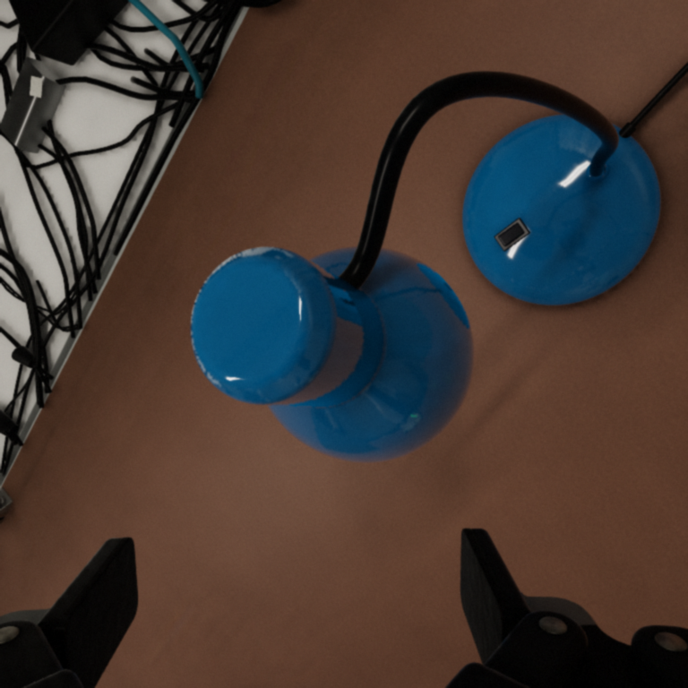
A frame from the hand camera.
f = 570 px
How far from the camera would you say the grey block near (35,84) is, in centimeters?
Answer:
68.0 cm.
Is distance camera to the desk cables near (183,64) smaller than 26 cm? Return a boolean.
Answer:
false
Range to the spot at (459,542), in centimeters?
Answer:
About 54.1 cm from the camera.
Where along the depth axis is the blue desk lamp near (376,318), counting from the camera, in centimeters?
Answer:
The depth is 22.5 cm.
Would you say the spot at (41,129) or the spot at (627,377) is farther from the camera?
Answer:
The spot at (41,129), it's more distant.
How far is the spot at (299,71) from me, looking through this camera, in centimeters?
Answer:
That's 54.3 cm.
